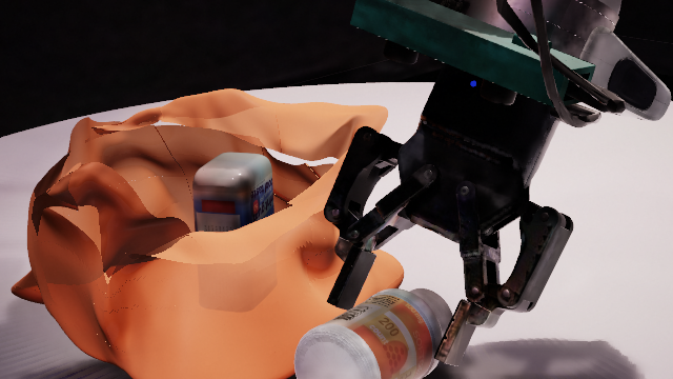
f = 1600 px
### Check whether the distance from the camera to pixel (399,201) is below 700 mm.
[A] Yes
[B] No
B

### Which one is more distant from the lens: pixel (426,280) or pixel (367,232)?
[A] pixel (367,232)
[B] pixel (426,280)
B

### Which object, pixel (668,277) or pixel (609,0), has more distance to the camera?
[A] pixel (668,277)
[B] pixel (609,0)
A

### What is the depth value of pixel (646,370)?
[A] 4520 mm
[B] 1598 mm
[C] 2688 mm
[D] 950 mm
D

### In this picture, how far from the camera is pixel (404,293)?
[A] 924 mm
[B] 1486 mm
A

